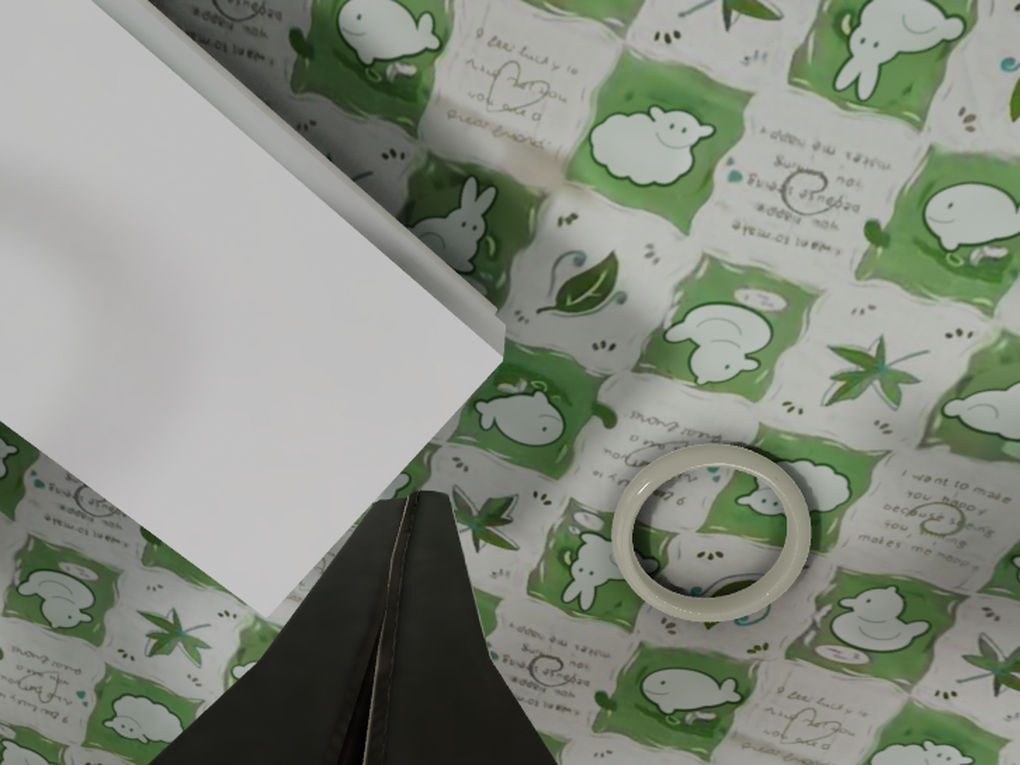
**Question:** What does the pale jade bangle at pixel <654, 592> measure across in centimetres?
**Answer:** Somewhere near 6.9 centimeters.

**Question:** How far into the scene is the pale jade bangle at pixel <654, 592>, counting from the camera in centimetres?
**Answer:** It's about 27.2 centimeters away.

